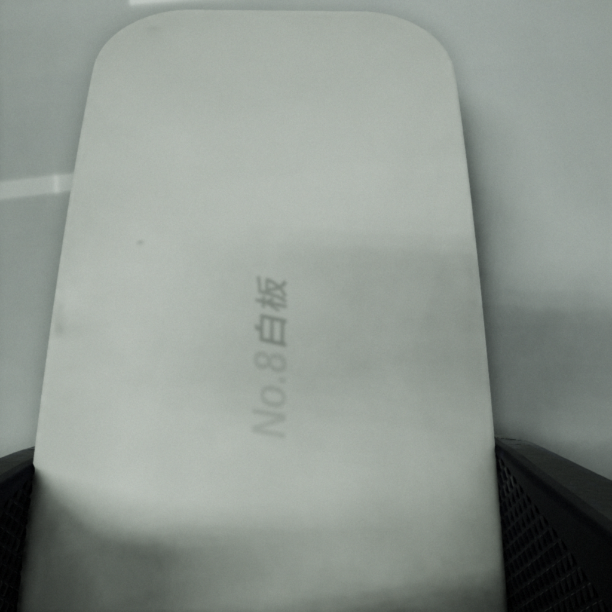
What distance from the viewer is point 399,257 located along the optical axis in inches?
3.65

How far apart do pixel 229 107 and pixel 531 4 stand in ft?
0.273

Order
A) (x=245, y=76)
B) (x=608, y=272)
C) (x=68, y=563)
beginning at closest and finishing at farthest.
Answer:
(x=68, y=563) → (x=245, y=76) → (x=608, y=272)

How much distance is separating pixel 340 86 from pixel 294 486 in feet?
0.205

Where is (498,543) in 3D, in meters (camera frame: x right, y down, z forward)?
(0.024, 0.030, 0.082)

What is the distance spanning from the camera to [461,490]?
0.083 meters

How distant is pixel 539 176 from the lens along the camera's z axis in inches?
5.28

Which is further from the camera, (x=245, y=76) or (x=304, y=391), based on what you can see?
(x=245, y=76)

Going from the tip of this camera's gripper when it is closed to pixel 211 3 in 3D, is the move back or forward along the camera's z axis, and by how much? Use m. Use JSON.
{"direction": "forward", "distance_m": 0.047}

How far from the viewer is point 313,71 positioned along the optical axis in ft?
0.352

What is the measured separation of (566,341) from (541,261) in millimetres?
16

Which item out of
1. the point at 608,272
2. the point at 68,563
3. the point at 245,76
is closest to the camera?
the point at 68,563

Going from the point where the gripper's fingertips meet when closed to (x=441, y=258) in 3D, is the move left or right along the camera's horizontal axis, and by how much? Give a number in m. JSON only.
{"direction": "right", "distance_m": 0.024}

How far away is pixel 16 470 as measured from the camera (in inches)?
3.21

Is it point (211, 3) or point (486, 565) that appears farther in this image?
point (211, 3)

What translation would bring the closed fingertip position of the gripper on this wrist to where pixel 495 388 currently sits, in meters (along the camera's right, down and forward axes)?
(0.040, -0.014, 0.022)

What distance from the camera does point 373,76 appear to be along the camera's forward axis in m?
0.107

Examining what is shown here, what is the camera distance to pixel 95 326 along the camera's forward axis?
3.51 inches

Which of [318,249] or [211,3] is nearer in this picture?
[318,249]

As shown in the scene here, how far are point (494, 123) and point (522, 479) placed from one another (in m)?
0.086

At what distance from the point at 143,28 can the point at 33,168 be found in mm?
41

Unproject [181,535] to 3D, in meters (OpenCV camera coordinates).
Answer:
(-0.015, 0.028, 0.080)

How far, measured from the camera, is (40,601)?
0.080m

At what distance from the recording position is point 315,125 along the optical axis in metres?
0.102

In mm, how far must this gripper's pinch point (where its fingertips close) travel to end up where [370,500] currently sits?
23

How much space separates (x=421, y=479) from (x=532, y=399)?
4.7cm

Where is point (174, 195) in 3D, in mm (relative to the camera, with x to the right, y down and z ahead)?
(-19, -16, 96)
